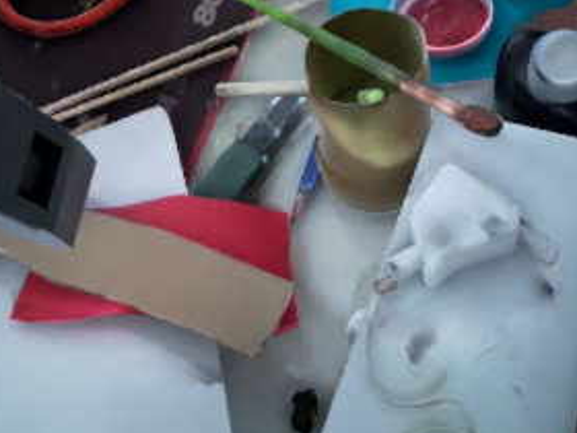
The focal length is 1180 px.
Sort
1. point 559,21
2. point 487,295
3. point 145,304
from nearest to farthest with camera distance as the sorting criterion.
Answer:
point 487,295 < point 145,304 < point 559,21

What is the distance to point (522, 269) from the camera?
551 millimetres

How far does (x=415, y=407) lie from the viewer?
0.528m

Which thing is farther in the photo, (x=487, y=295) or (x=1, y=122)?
(x=487, y=295)

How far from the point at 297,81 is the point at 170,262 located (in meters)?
0.154

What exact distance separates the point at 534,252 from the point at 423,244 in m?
0.055

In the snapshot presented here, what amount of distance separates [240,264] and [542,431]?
0.181 metres

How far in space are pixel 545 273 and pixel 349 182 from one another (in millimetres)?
136

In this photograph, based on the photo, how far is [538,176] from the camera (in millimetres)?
570

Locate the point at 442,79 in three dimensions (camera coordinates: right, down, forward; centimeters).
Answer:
(9.1, -8.1, 70.4)

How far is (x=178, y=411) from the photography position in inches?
22.84

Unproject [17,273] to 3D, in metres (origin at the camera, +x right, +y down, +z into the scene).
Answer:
(-0.151, 0.032, 0.652)

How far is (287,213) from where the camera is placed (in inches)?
26.56

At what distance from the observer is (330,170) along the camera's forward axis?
0.650m

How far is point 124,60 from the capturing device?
0.737 meters

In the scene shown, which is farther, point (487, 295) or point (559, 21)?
point (559, 21)

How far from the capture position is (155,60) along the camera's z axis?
0.728m
